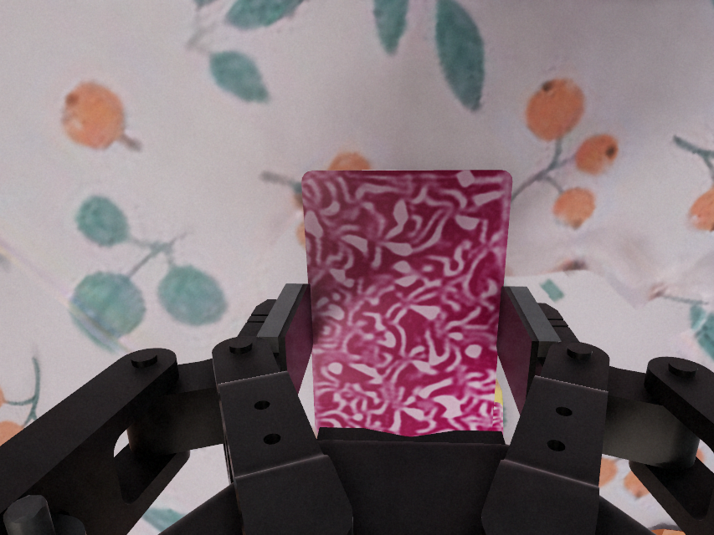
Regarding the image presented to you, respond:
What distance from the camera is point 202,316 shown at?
0.780 feet

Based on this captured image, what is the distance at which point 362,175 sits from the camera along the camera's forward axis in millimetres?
140

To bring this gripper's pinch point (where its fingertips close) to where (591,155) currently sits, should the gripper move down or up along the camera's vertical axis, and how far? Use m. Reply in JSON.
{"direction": "up", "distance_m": 0.059}

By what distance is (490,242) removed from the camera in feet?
0.48

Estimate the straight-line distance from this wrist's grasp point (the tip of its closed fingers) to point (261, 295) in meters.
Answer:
0.10

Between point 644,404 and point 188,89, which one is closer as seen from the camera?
point 644,404

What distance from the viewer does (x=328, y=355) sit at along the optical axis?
0.530ft

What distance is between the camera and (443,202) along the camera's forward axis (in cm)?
14.2

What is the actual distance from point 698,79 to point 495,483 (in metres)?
0.19

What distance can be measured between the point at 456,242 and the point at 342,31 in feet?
0.32

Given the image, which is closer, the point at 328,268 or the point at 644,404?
the point at 644,404

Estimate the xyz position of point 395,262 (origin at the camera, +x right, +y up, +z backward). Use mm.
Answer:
(11, 1, -149)

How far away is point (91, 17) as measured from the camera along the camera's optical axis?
0.20m

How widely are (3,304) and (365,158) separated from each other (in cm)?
17.7

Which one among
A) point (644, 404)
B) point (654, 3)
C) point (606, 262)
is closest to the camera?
point (644, 404)

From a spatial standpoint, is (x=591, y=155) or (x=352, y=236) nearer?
(x=352, y=236)

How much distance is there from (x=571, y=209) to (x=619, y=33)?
0.216 ft

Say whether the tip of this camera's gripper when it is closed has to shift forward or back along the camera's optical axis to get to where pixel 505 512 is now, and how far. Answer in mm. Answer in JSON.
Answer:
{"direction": "back", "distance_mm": 94}

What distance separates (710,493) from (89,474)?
11.1 centimetres

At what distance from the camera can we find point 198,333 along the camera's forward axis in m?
0.24

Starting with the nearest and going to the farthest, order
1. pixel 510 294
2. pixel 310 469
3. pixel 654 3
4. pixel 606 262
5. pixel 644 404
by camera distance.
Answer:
pixel 310 469
pixel 644 404
pixel 510 294
pixel 654 3
pixel 606 262

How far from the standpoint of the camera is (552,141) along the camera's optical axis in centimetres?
20.0

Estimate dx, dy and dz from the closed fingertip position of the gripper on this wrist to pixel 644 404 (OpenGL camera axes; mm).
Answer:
(42, -11, 54)

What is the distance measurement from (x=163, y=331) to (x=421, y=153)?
0.14m

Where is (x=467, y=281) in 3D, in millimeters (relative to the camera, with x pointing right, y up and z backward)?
(32, -4, -150)

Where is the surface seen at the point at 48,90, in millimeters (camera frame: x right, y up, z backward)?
(-120, 69, -208)

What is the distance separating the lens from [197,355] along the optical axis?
24.5 cm
